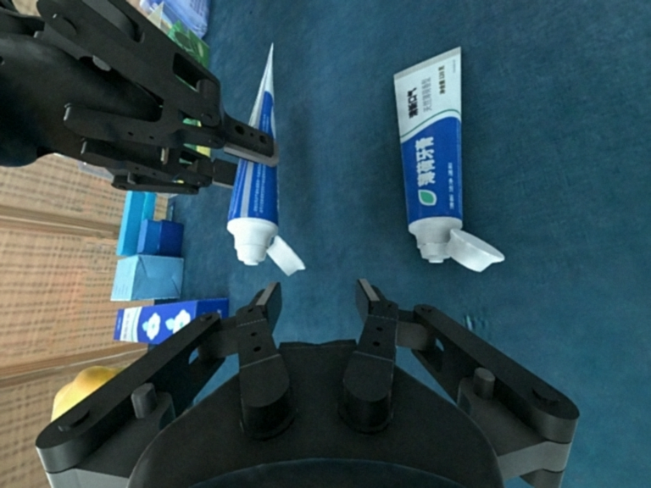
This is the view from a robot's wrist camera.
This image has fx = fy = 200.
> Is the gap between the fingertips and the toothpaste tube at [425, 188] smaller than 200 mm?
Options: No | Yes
Yes
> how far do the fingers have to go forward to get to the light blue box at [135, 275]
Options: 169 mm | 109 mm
169 mm
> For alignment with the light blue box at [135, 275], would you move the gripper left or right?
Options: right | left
left
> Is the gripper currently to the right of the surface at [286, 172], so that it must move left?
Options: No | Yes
Yes
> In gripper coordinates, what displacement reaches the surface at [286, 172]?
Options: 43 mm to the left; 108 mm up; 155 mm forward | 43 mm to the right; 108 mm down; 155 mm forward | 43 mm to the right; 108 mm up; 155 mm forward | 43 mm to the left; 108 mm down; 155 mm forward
43 mm to the left; 108 mm up; 155 mm forward
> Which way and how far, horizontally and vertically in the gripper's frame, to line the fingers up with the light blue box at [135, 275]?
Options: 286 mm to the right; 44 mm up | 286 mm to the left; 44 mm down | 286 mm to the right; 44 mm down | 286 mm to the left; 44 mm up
286 mm to the left; 44 mm down
